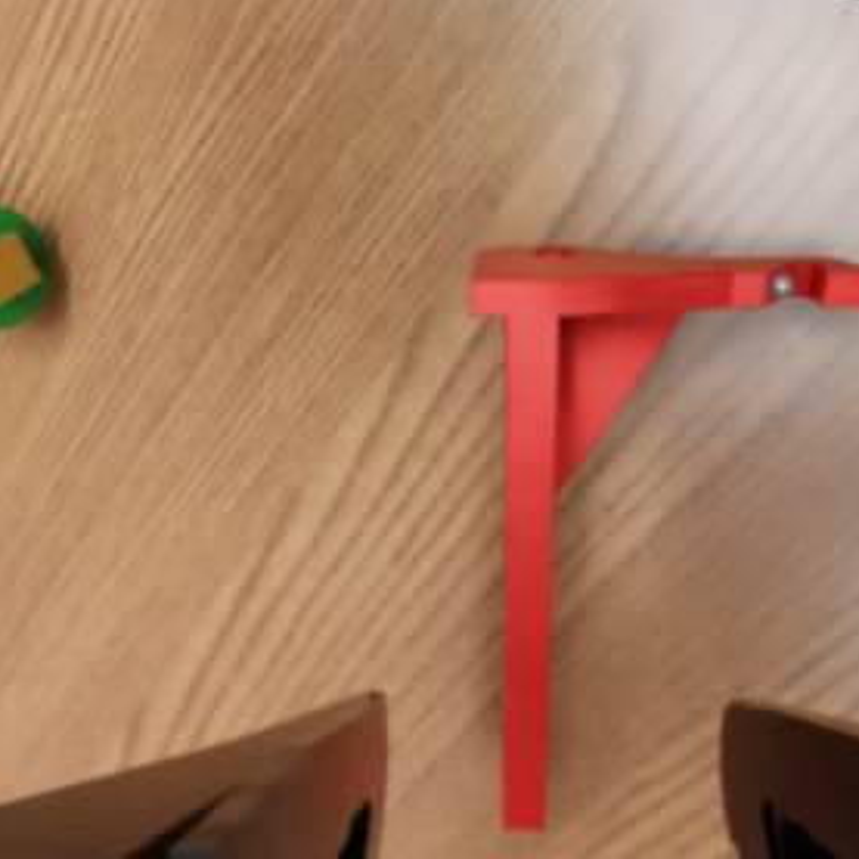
How should I move — left/right, up/down — so the gripper aims at the red bracket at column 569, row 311 in meters?
It needs 0.006 metres to the right and 0.057 metres up.
From the wrist cam's point of view, where is the surface at column 88, row 221 relative to the gripper's aim, horizontally and vertically in meters?
Jog 0.137 metres to the left and 0.089 metres up.
Going 0.03 metres along the direction the fingers point: short of the red bracket still? Answer yes or no.
yes
How much farther forward along the gripper's axis is the surface at column 88, row 221 than the fingertips in meters?
Looks like 0.137 metres.
